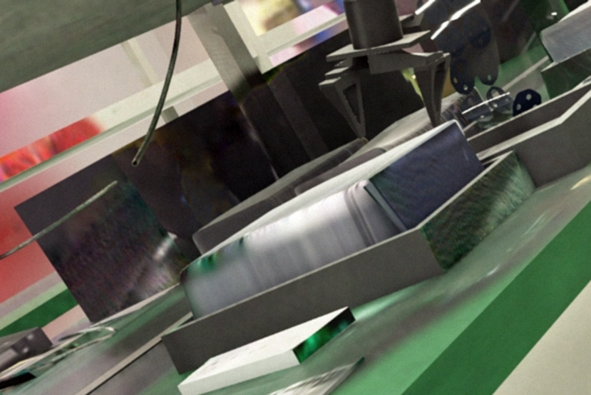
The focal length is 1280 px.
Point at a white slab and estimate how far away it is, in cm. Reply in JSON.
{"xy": [296, 348], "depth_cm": 108.7}
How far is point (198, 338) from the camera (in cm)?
131.5
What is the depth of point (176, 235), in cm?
221.6
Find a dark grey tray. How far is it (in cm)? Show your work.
Location: (254, 322)
Endpoints: (175, 367), (533, 182)
Apparent size = √((533 − 175)² + (367 − 182)²) = 403 px
Actual size ≈ 41.6 cm
Distance = focal length × actual size ÷ apparent size = 1280 × 41.6 ÷ 403 = 132.1 cm
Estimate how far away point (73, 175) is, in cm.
224.6
